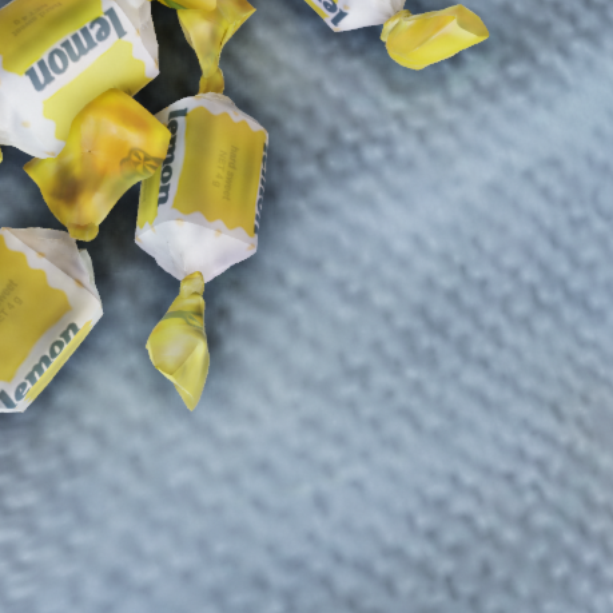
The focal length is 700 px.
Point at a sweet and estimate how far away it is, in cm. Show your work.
Position in the image: (219, 221)
Opposite edges: (140, 192), (261, 207)
Size in pixels = sqrt((261 - 140)**2 + (207 - 192)**2) = 122 px
True size ~ 1.5 cm
Distance = focal length * true size / size in pixels = 700 * 1.5 / 122 = 8.6 cm
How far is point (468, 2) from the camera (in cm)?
11.1
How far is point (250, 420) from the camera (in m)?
0.099
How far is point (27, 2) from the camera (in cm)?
8.3
